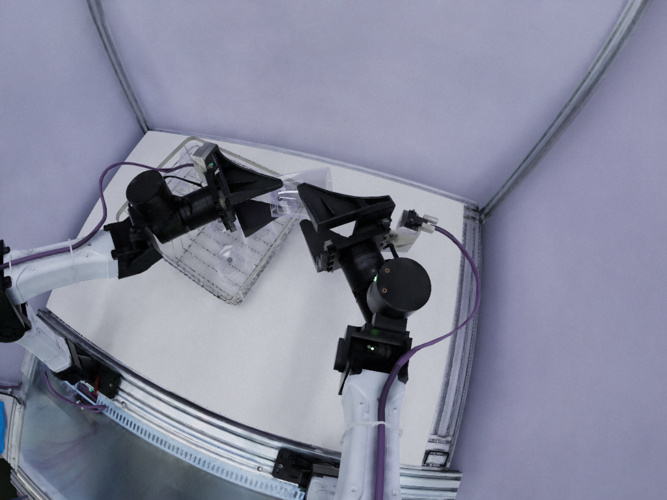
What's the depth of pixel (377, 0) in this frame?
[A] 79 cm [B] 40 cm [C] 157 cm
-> [B] 40 cm
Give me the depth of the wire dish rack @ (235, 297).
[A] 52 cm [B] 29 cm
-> [A] 52 cm
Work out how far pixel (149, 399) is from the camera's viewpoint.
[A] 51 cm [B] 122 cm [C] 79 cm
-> [A] 51 cm
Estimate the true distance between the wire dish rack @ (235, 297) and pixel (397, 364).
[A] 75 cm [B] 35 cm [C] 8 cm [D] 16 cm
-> [B] 35 cm
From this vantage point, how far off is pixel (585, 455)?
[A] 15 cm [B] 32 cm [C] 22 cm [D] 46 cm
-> [C] 22 cm
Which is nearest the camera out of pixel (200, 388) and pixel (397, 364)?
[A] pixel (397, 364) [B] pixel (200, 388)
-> [A] pixel (397, 364)
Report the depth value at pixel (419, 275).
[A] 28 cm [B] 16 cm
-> [A] 28 cm
